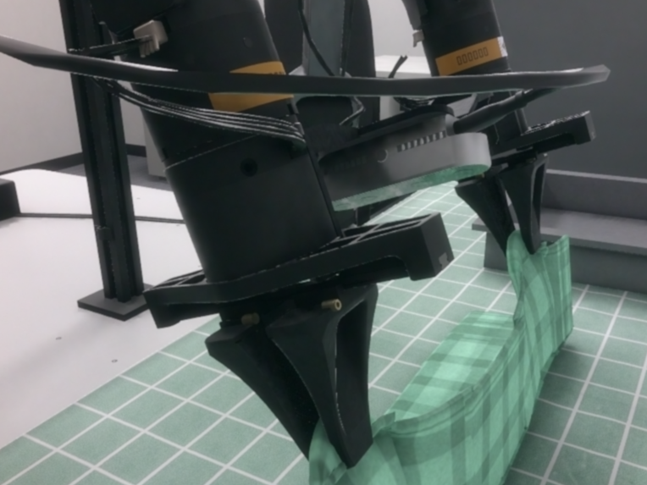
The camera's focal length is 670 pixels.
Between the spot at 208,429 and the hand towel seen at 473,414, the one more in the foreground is the hand towel seen at 473,414.
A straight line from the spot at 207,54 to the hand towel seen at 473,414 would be 23.6 centimetres long.
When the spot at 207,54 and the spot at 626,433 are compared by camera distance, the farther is the spot at 626,433.
